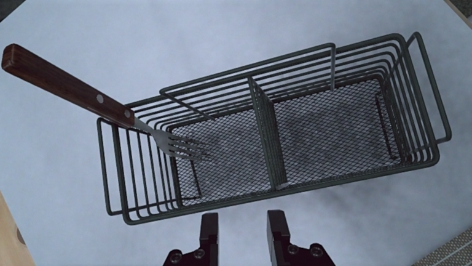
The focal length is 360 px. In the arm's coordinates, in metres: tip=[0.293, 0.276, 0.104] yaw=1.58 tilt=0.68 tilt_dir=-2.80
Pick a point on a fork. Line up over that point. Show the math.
Fork: pixel (64, 84)
Where the gripper would land: (281, 200)
Gap right in the image ≈ -0.099 m
Gap up in the image ≈ 0.080 m
Image right, in the arm's axes = (cos(yaw), sin(yaw)) = (cos(1.58), sin(1.58)) = (-0.009, 1.000)
Image up, in the arm's axes = (-sin(yaw), cos(yaw)) = (-1.000, -0.009)
Move = gap right * image right + gap up * image up = -0.099 * (-0.009, 1.000) + 0.080 * (-1.000, -0.009) = (-0.079, -0.100) m
Target = tip + move = (0.293, 0.276) + (-0.079, -0.100) = (0.214, 0.176) m
Length of the move = sqrt((-0.079)^2 + (-0.100)^2) = 0.127 m
Already lined up (within 0.02 m)? 0.127 >= 0.02, so no
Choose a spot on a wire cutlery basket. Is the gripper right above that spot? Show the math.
Wire cutlery basket: pixel (269, 123)
Where the gripper would land: (281, 200)
Gap right in the image ≈ 0.003 m
Gap up in the image ≈ 0.064 m
Image right, in the arm's axes = (cos(yaw), sin(yaw)) = (cos(1.58), sin(1.58)) = (-0.009, 1.000)
Image up, in the arm's axes = (-sin(yaw), cos(yaw)) = (-1.000, -0.009)
Move = gap right * image right + gap up * image up = 0.003 * (-0.009, 1.000) + 0.064 * (-1.000, -0.009) = (-0.064, 0.002) m
Target = tip + move = (0.293, 0.276) + (-0.064, 0.002) = (0.229, 0.278) m
Length of the move = sqrt((-0.064)^2 + 0.002^2) = 0.064 m
Lined up (within 0.02 m)? 0.064 >= 0.02, so no
